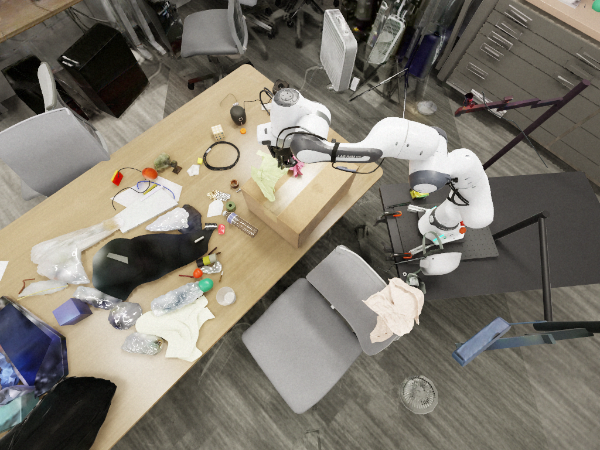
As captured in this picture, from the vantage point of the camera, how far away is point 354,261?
1097mm

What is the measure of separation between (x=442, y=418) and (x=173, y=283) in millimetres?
1918

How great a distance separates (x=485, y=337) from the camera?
702 mm

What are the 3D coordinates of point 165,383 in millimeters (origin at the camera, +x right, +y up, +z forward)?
(-601, -709, 1225)

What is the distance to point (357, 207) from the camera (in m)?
2.325

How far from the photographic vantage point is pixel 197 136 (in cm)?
167.4

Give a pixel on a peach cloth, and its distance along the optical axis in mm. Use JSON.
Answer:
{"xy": [401, 304], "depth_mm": 1003}

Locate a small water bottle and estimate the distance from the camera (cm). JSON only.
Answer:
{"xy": [244, 228], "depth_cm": 142.3}

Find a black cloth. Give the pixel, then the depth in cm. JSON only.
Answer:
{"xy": [155, 259], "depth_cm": 133.8}

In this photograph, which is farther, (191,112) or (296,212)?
(191,112)

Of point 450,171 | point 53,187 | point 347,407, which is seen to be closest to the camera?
point 450,171

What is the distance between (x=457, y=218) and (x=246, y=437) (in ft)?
5.980

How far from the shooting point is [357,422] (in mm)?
1801

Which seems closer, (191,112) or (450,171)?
(450,171)

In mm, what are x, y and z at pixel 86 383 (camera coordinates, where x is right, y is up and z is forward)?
(-901, -668, 1156)

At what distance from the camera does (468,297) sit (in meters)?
2.091

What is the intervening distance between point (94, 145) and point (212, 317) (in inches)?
45.47

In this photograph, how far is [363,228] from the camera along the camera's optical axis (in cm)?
226.2

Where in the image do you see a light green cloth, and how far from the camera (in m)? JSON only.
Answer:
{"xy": [268, 165], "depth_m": 1.107}

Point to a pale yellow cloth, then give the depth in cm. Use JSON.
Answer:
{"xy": [182, 329], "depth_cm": 125.7}

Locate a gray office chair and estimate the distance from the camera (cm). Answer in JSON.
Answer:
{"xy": [292, 336], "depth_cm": 145.8}

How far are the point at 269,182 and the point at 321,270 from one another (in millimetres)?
448

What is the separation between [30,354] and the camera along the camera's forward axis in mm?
1227
